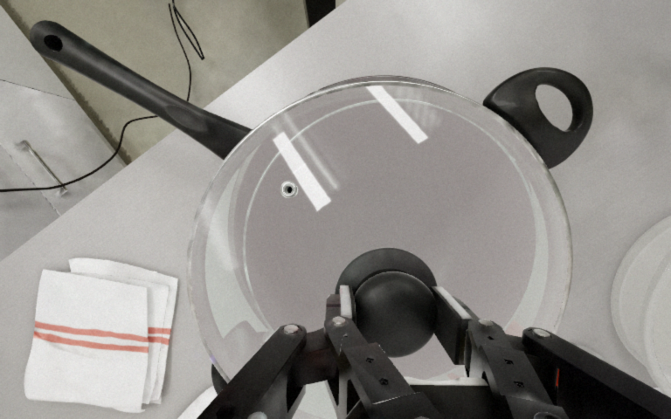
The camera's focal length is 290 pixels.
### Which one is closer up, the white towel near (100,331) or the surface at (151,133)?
The white towel near (100,331)

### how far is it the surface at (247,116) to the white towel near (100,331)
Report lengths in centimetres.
31.5 centimetres

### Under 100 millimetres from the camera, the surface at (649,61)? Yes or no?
No

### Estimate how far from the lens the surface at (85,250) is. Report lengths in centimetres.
35.0 centimetres

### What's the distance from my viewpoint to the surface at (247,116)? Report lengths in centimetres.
33.0 centimetres

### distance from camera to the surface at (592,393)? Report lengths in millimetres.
87 millimetres

